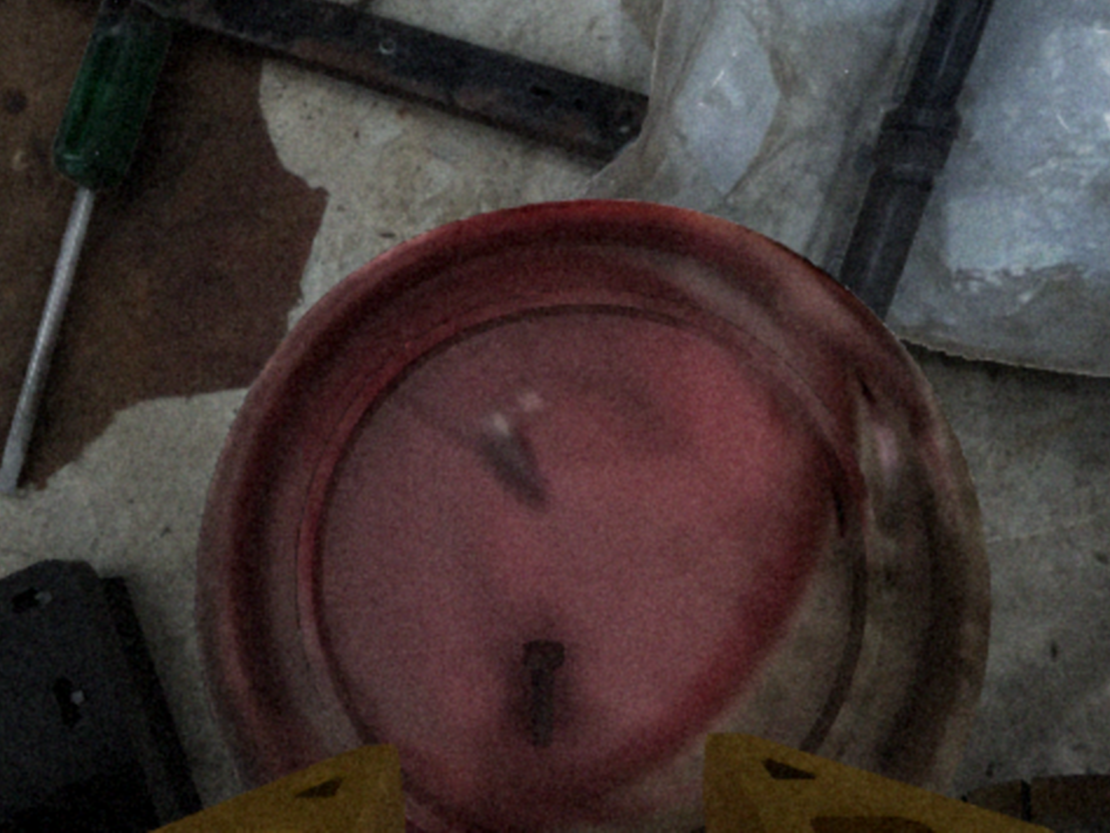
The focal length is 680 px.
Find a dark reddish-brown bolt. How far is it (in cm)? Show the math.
Position in the image: (542, 731)
Opposite edges: (543, 639), (543, 746)
Apparent size = 746 - 639 = 107 px
Real size ≈ 1.9 cm
Distance from the camera = focal length × real size / apparent size = 680 × 1.9 / 107 = 12.1 cm
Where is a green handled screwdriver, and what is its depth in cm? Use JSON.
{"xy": [115, 83], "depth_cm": 25.5}
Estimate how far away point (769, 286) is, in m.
0.142
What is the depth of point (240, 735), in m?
0.124
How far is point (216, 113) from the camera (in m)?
0.277
